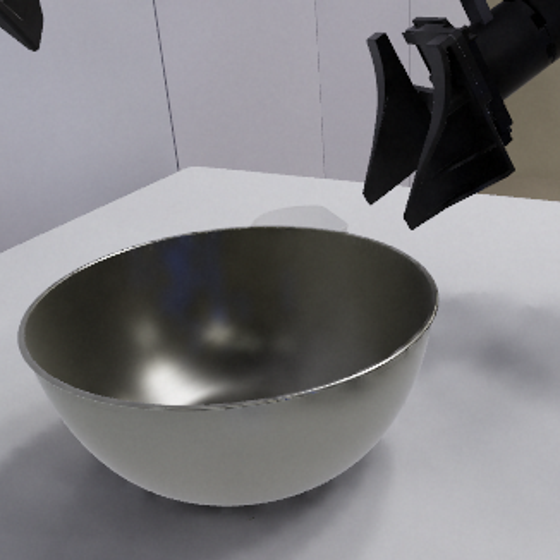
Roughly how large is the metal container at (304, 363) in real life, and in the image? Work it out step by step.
Actual size ≈ 17.4 cm
Opposite edges: (39, 381), (425, 351)
Size in pixels = √((425 - 39)² + (381 - 351)²) = 387 px
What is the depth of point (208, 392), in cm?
48.9
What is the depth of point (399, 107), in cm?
58.0
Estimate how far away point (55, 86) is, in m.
0.814
